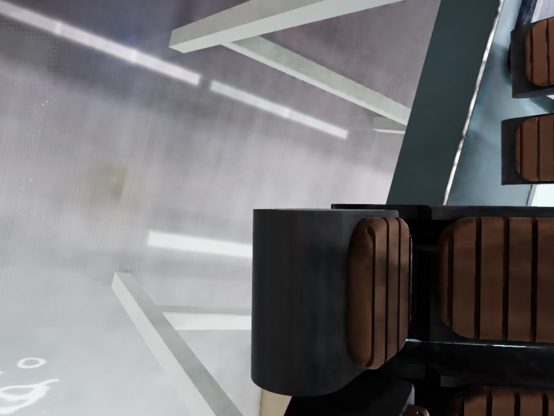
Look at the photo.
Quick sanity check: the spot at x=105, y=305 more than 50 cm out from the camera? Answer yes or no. yes
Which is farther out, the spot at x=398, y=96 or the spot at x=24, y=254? spot at x=398, y=96
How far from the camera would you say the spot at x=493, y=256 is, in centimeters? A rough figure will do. 6
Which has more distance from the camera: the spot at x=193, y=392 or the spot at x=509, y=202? spot at x=193, y=392
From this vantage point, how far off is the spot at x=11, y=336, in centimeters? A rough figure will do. 74
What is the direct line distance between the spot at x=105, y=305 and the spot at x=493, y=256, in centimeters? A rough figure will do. 85
